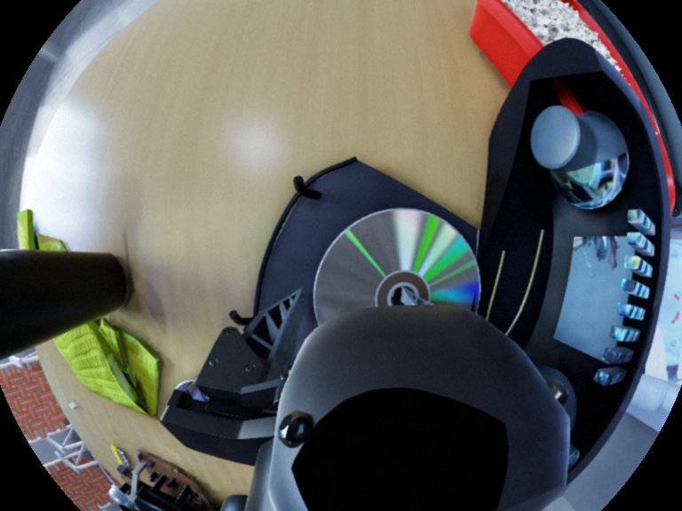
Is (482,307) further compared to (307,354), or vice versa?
(482,307)

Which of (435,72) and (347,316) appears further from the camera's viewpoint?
(435,72)

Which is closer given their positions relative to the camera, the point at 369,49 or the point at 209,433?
the point at 209,433

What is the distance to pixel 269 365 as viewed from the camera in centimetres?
9.0

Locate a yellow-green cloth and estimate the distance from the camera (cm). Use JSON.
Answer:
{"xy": [129, 378], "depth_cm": 17.4}

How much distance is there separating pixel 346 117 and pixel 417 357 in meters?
0.186

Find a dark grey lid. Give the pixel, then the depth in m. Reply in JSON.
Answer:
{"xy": [337, 199], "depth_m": 0.163}

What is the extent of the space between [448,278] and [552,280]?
0.111 m

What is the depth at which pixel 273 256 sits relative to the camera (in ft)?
0.541

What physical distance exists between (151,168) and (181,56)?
0.419ft

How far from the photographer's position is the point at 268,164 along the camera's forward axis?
0.169m

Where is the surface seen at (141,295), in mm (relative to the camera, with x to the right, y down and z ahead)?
(-179, 36, 174)

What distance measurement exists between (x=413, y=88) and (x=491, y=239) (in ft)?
0.444

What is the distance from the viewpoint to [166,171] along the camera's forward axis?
0.169 meters

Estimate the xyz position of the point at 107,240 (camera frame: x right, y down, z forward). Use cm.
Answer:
(-22.9, -1.4, 17.2)

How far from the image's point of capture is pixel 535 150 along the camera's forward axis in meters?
0.120

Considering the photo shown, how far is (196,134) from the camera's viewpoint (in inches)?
6.60

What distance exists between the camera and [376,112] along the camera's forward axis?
0.167 meters

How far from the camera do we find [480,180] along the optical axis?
0.170 meters
